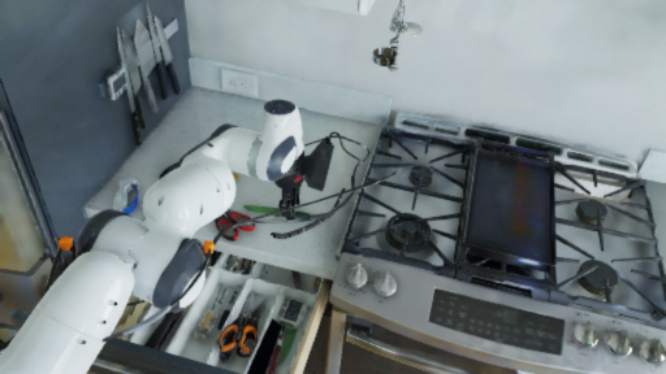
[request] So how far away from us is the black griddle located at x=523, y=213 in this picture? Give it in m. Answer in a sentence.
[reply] From the lens, the black griddle located at x=523, y=213 is about 1.49 m away.
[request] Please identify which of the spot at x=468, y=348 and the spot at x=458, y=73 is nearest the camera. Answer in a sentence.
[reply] Looking at the spot at x=468, y=348 and the spot at x=458, y=73, what sits nearer the lens is the spot at x=468, y=348.
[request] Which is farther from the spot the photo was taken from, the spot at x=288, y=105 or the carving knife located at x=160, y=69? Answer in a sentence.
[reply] Seen from the camera, of the spot at x=288, y=105 and the carving knife located at x=160, y=69 the further one is the carving knife located at x=160, y=69.
